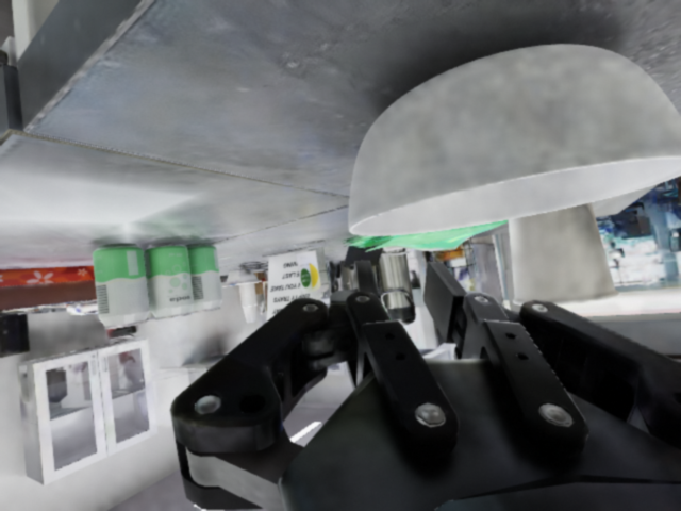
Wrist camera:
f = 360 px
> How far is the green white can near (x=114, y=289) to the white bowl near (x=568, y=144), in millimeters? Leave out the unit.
563
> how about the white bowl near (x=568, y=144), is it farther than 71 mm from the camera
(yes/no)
yes
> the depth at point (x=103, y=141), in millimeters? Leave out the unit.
200
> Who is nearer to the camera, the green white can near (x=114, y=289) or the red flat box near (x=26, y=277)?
green white can
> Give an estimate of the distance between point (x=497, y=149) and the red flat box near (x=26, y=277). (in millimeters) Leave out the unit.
813
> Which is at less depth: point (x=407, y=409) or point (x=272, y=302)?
point (x=407, y=409)
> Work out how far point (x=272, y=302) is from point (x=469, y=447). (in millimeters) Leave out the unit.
1026
